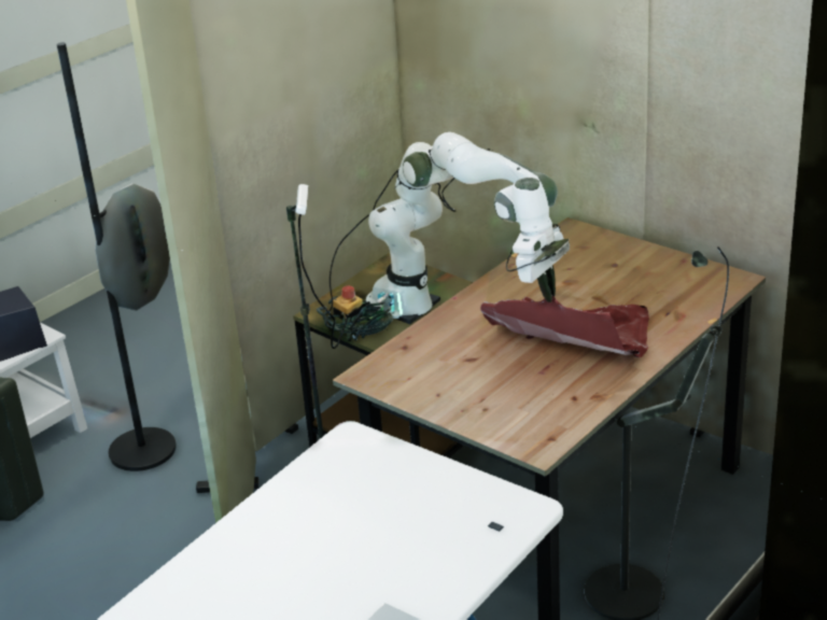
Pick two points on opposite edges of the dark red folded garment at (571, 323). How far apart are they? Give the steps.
Actual size: about 48.6 cm
Edge pixels: (482, 313), (646, 332)
Size in the image = sqrt((646 - 482)^2 + (332 - 313)^2) = 165 px
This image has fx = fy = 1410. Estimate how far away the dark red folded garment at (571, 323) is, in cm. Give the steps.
Distance from the camera = focal length * actual size / size in the image = 1410 * 48.6 / 165 = 415.3 cm
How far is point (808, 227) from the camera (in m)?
3.303
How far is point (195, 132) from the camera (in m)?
4.004
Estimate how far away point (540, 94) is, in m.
4.654
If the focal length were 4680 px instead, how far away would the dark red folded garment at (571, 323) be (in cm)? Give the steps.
Distance from the camera = focal length * actual size / size in the image = 4680 * 48.6 / 165 = 1378.5 cm
